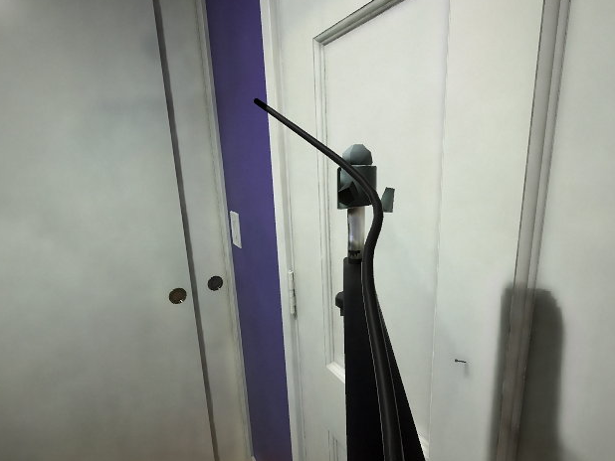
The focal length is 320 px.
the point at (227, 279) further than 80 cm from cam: Yes
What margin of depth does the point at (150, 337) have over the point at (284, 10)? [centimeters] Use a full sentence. The point at (150, 337) is more remote from the camera than the point at (284, 10) by 49.7 cm.
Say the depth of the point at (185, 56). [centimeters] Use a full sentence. The camera's distance to the point at (185, 56) comes out to 110.9 cm.
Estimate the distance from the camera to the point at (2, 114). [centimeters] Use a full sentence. The point at (2, 114) lies at roughly 87.0 cm from the camera.
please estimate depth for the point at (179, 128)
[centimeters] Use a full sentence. From where the picture was taken, the point at (179, 128) is about 113.6 cm away.
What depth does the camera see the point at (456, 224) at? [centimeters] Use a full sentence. The scene depth at the point at (456, 224) is 39.8 cm.
